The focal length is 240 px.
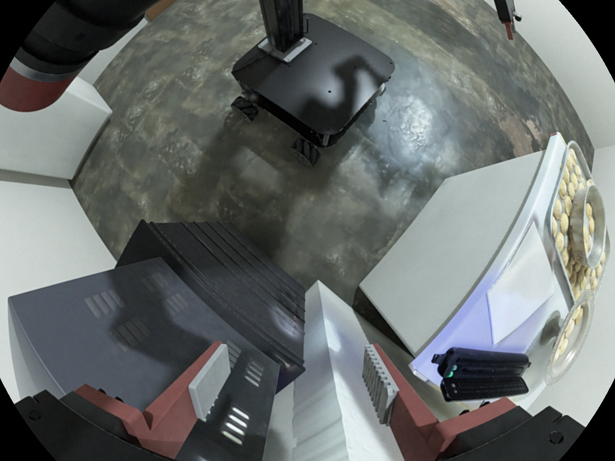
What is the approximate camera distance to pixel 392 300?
76.1cm

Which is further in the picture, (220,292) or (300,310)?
(300,310)

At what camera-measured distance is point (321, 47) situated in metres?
0.844

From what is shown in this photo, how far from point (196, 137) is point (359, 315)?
1.336 meters

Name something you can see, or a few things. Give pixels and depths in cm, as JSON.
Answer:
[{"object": "large silver baking tray", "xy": [549, 225], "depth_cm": 36.4}, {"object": "round silver pan", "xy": [572, 219], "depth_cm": 35.1}, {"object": "silver serving dish", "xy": [552, 330], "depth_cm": 36.7}, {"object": "white flat sheet", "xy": [523, 300], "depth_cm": 37.6}, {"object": "black vacuum sealer", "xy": [462, 379], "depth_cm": 35.9}]

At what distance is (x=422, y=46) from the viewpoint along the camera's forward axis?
1135mm

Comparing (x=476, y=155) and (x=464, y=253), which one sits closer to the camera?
(x=464, y=253)

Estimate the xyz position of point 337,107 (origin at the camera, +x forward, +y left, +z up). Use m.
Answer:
(0.857, -0.119, 0.496)

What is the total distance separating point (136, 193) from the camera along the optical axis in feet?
3.852

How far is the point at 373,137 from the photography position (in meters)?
1.164

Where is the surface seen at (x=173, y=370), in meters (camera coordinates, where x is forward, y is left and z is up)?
(0.246, 0.185, -0.192)

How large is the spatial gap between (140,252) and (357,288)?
1.018 meters

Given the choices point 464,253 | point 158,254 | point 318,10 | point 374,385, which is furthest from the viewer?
point 318,10

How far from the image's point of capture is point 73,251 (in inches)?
34.87

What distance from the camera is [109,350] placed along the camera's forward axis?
0.186 meters

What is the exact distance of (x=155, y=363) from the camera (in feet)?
0.763

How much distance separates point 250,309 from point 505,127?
1.926 m

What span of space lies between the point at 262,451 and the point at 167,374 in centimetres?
16.8
